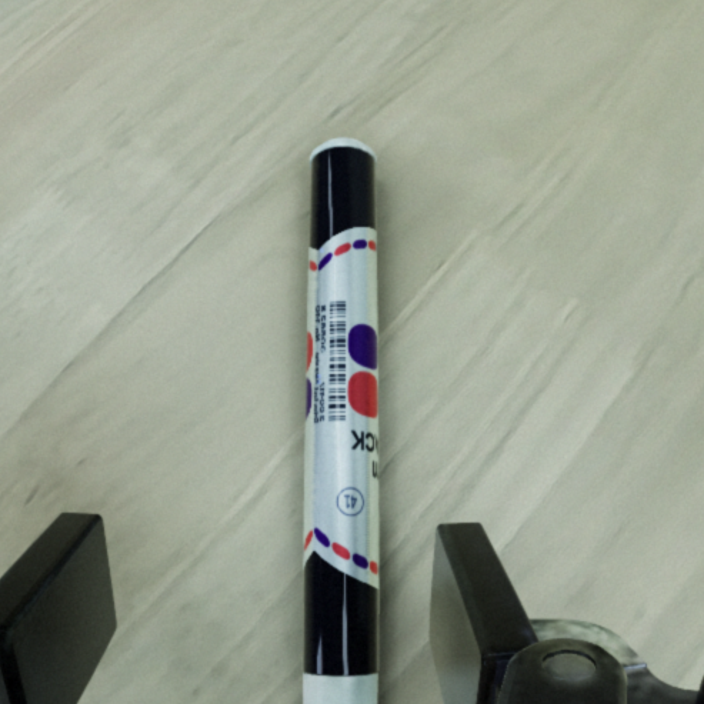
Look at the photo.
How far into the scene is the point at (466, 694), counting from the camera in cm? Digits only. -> 7.5
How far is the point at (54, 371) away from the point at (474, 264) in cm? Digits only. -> 10.3
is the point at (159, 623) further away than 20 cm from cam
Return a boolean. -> False
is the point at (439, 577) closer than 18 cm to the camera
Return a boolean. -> True
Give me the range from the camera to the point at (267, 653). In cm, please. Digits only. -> 13.5
